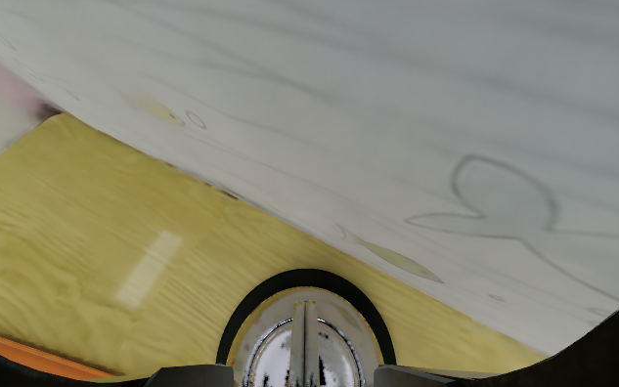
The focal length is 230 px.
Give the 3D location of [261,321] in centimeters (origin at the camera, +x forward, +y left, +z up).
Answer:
(18.6, 3.8, -10.2)

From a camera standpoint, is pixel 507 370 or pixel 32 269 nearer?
pixel 507 370

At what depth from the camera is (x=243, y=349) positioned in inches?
6.96

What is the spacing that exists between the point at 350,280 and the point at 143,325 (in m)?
0.232

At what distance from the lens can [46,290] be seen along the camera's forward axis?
0.888ft

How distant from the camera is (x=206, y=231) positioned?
11.92 inches

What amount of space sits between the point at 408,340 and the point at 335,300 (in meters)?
0.112

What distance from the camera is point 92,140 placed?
37.4cm

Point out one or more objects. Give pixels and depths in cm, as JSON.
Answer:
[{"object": "silver teapot", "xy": [308, 304], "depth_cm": 14.9}]

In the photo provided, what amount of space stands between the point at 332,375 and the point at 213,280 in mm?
174

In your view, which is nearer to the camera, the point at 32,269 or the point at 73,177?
the point at 32,269

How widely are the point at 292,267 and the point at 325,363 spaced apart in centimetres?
12.7

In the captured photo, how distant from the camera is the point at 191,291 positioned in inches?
10.60

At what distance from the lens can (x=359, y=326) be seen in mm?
187

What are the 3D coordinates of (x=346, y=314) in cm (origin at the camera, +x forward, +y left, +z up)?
(19.1, -3.0, -9.9)

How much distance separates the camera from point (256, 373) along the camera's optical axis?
0.161m

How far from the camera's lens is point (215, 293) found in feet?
0.880

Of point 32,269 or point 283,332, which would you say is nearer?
point 283,332
